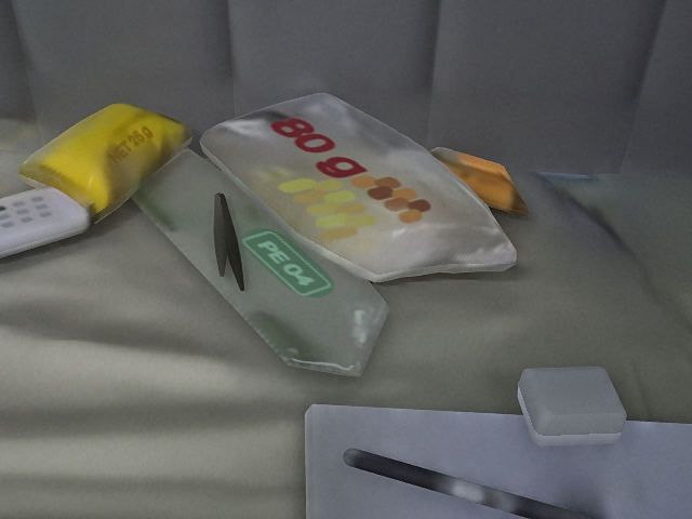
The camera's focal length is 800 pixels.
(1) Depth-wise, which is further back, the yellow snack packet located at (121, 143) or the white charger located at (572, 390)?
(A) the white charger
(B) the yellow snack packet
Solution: B
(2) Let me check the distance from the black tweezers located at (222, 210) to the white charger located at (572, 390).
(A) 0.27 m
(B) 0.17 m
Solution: A
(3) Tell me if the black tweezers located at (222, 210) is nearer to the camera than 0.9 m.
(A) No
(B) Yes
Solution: B
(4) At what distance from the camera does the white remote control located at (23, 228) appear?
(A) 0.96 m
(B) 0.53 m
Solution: B
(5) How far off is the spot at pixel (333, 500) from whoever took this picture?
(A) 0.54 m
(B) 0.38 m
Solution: B
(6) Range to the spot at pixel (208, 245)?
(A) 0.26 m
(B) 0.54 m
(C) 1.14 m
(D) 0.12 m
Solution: B
